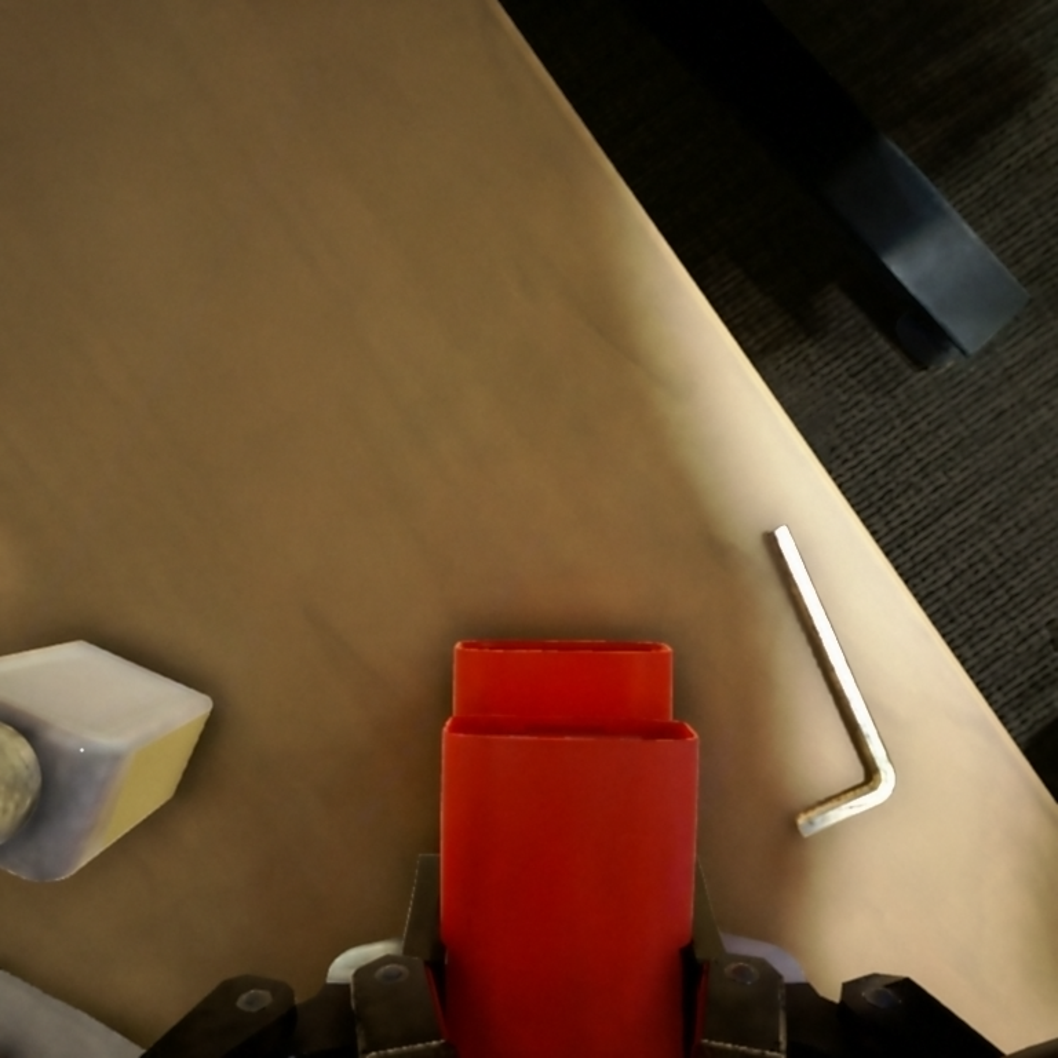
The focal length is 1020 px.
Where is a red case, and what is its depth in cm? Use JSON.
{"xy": [488, 664], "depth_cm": 18.2}
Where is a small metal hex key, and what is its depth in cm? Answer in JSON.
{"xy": [836, 813], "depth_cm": 20.3}
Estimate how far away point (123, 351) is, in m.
0.207
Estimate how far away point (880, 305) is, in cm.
98.1
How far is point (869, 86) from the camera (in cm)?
98.4
